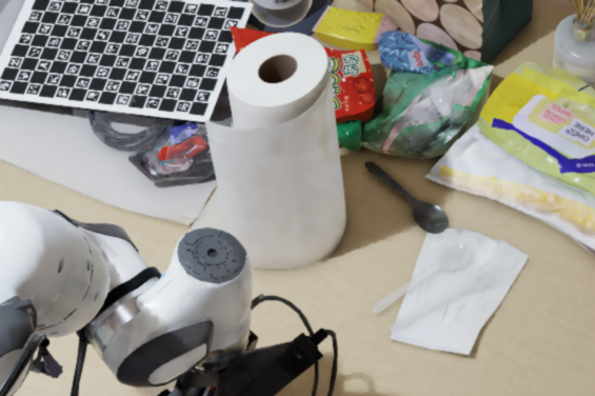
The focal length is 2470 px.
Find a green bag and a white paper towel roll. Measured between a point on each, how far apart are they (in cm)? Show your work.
Green bag: pixel (449, 102), depth ≈ 298.7 cm
White paper towel roll: pixel (285, 185), depth ≈ 278.5 cm
Difference across the image ≈ 23.0 cm
Depth difference = 298.7 − 278.5 = 20.2 cm
Distance = √(difference across the image² + depth difference²) = √(23.0² + 20.2²) = 30.6 cm
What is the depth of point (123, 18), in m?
3.130
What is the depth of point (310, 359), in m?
2.630
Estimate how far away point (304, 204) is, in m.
2.826
